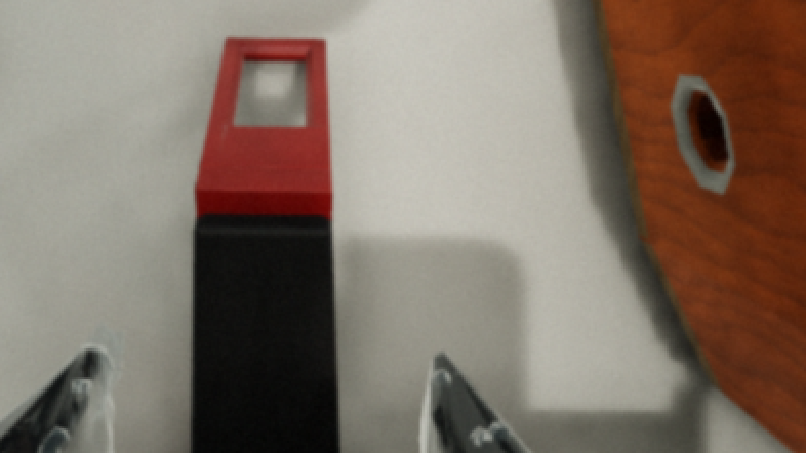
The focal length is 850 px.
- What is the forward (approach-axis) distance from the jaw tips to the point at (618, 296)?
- 1.4 inches
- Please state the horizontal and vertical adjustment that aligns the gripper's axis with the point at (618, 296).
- Right 2.3 inches, down 0.7 inches
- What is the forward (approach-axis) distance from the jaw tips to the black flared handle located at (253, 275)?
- 0.2 inches
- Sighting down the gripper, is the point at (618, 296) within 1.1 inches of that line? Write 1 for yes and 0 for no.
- 0
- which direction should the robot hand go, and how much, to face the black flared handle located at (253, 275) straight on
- Left 0.1 inches, up 0.5 inches
